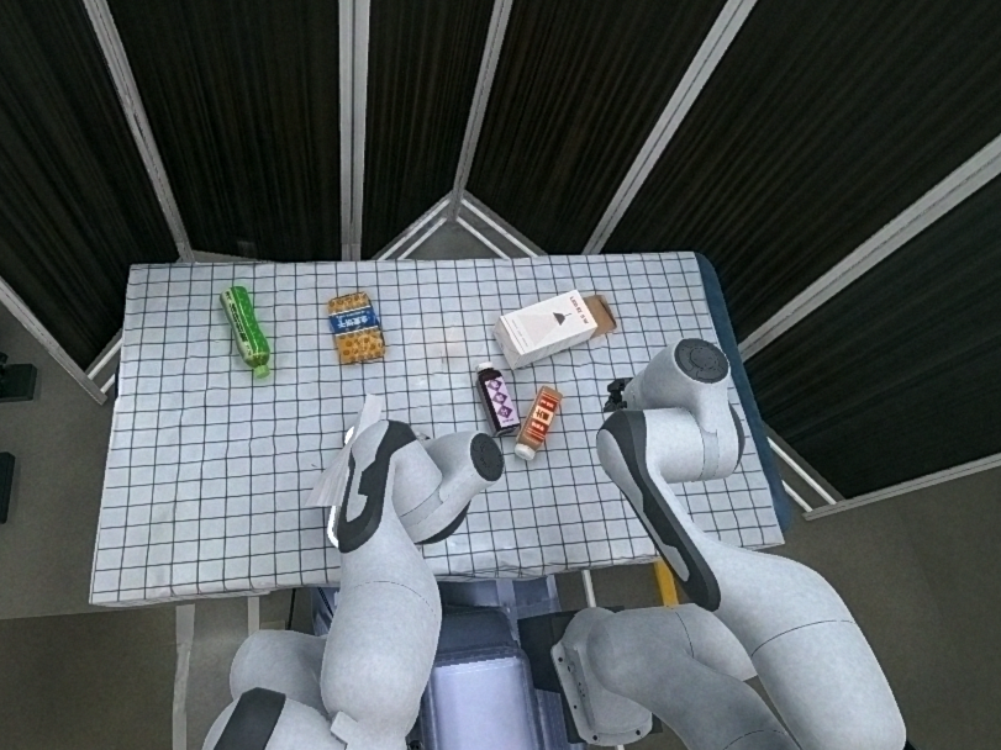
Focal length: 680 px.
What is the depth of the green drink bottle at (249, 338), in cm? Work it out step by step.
Actual size ~ 19.1 cm
Endpoints: (231, 287), (259, 366)
Size in the image = sqrt((259 - 231)**2 + (366 - 287)**2) = 84 px
Distance from the camera = focal length * actual size / size in the image = 680 * 19.1 / 84 = 154.6 cm
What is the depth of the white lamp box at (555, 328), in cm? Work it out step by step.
Actual size ~ 11.7 cm
Endpoints: (544, 301), (563, 348)
Size in the image = sqrt((563 - 544)**2 + (348 - 301)**2) = 51 px
Distance from the camera = focal length * actual size / size in the image = 680 * 11.7 / 51 = 156.0 cm
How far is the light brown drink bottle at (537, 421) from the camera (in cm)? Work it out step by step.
Actual size ~ 13.8 cm
Endpoints: (527, 446), (552, 389)
Size in the image = sqrt((552 - 527)**2 + (446 - 389)**2) = 62 px
Distance from the camera = focal length * actual size / size in the image = 680 * 13.8 / 62 = 151.4 cm
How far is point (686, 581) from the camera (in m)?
0.754
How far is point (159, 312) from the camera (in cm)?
151.8
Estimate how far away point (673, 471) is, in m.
0.848
